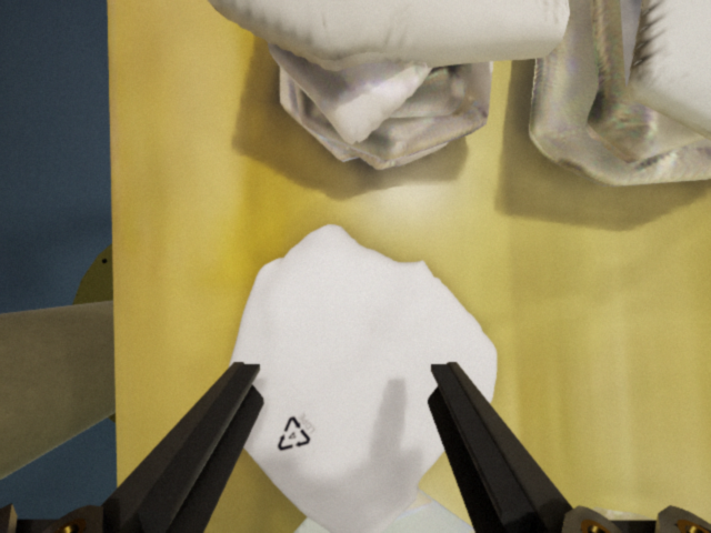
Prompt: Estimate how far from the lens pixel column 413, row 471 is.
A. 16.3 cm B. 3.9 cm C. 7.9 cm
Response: A. 16.3 cm

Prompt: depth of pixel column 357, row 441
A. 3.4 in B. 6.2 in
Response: B. 6.2 in

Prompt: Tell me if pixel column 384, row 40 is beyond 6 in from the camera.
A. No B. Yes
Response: A. No

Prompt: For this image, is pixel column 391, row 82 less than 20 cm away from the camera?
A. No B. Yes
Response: B. Yes

